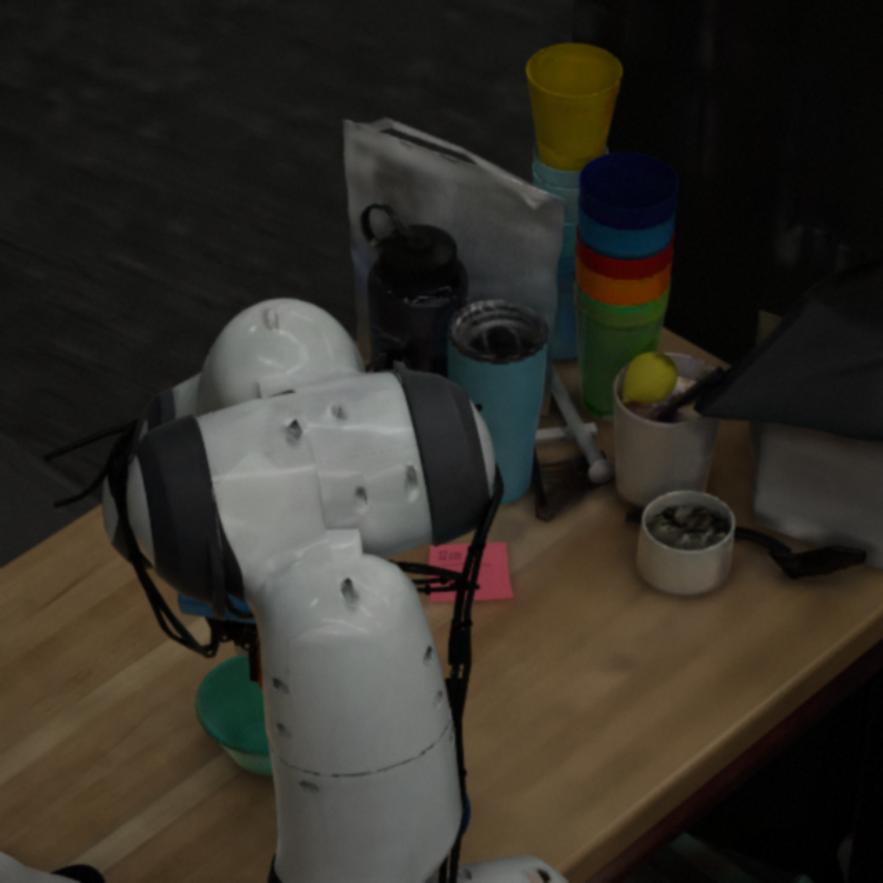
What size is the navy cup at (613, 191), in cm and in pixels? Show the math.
Physical size ≈ 9.3 cm
Opposite edges: (579, 191), (677, 191)
Apparent size = 677 - 579 = 98 px
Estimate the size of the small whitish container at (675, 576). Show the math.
Physical size ≈ 9.7 cm
Opposite edges: (679, 595), (691, 491)
Apparent size = √((691 - 679)² + (595 - 491)²) = 105 px
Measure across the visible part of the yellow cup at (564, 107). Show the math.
Physical size ≈ 7.5 cm
Opposite edges: (532, 111), (615, 103)
Apparent size = √((615 - 532)² + (111 - 103)²) = 83 px
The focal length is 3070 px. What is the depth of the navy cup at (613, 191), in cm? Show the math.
Depth = focal length × physical size / apparent size = 3070 × 9.3 / 98 = 291.3 cm
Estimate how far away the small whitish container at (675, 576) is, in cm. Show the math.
Depth = focal length × physical size / apparent size = 3070 × 9.7 / 105 = 283.6 cm
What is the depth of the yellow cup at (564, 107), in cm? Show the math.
Depth = focal length × physical size / apparent size = 3070 × 7.5 / 83 = 277.4 cm
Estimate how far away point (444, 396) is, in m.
1.809
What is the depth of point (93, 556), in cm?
274.0
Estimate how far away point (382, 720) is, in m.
1.759
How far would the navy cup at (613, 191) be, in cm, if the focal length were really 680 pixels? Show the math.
Depth = focal length × physical size / apparent size = 680 × 9.3 / 98 = 64.5 cm
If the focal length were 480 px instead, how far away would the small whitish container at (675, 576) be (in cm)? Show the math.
Depth = focal length × physical size / apparent size = 480 × 9.7 / 105 = 44.3 cm
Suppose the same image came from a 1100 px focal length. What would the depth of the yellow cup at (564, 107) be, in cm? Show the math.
Depth = focal length × physical size / apparent size = 1100 × 7.5 / 83 = 99.4 cm
